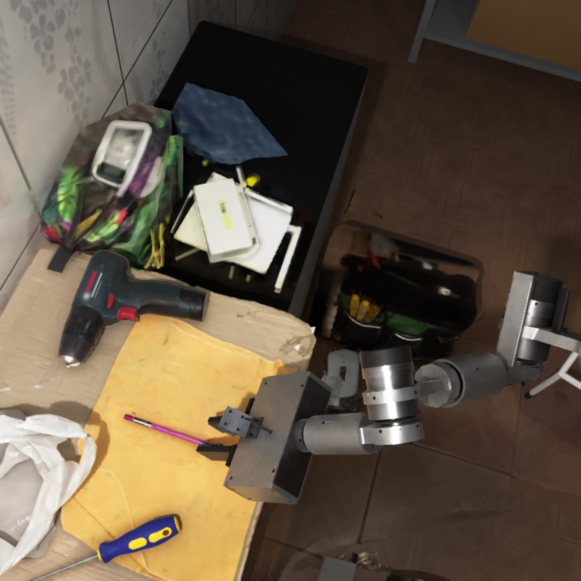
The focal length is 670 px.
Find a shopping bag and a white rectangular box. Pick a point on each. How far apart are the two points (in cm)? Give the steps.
Shopping bag: at (87, 195), depth ≈ 106.9 cm
White rectangular box: at (219, 226), depth ≈ 121.2 cm
Difference in the image plane ≈ 19.9 cm
Depth difference = 121.2 - 106.9 = 14.3 cm
Total distance = sqrt(difference in the image plane^2 + depth difference^2) = sqrt(19.9^2 + 14.3^2) = 24.5 cm
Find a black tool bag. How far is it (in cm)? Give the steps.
Position in the image: (433, 296)
Opposite edges: (319, 274), (475, 321)
Span in pixels = sqrt((475 - 319)^2 + (321 - 274)^2) = 163 px
Actual span ≈ 41.4 cm
Depth = focal length * actual span / span in pixels = 670 * 41.4 / 163 = 170.2 cm
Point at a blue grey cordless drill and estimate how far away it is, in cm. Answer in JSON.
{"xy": [81, 331], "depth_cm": 93.7}
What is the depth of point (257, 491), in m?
0.736
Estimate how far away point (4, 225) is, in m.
0.967
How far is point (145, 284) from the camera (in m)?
0.988
